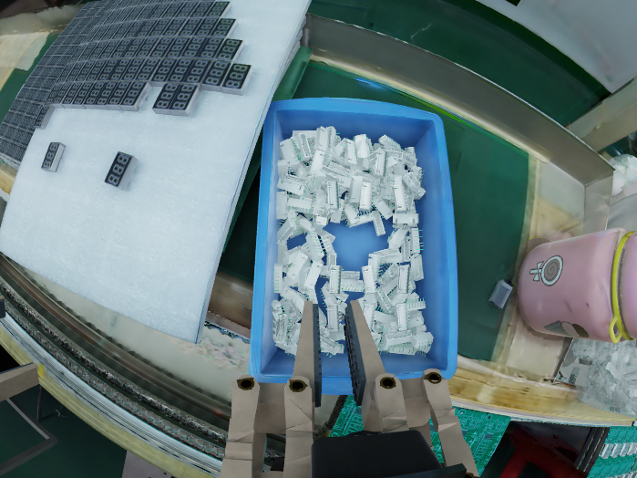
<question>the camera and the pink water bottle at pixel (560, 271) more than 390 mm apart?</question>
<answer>No.</answer>
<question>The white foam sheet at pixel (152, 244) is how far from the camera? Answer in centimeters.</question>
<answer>Around 16.5 cm.</answer>
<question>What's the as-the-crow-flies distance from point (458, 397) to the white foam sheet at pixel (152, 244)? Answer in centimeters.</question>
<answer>Around 27.6 cm.</answer>
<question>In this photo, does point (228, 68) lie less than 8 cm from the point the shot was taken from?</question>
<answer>No.</answer>
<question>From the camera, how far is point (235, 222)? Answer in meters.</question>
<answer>Around 0.245 m.</answer>
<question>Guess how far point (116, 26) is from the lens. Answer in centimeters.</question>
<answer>Around 18.8 cm.</answer>
